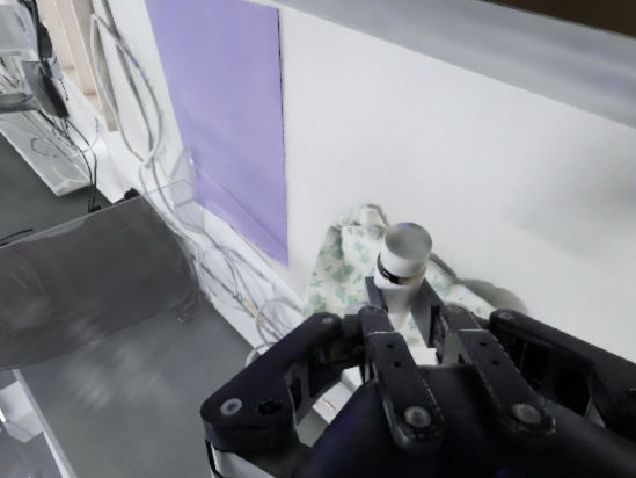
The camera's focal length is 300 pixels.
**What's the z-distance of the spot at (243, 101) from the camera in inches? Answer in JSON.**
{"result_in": 15.2}

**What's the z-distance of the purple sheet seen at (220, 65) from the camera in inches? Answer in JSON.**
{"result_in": 15.3}

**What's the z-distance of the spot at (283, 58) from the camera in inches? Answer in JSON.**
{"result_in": 12.4}

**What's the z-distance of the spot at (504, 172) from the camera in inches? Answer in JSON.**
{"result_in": 8.1}

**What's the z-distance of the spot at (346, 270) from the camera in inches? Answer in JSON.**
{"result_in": 12.9}

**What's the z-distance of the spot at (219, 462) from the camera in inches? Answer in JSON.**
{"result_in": 3.0}

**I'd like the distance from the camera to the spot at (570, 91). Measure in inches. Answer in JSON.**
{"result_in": 6.5}

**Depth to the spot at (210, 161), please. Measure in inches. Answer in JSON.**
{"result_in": 20.2}

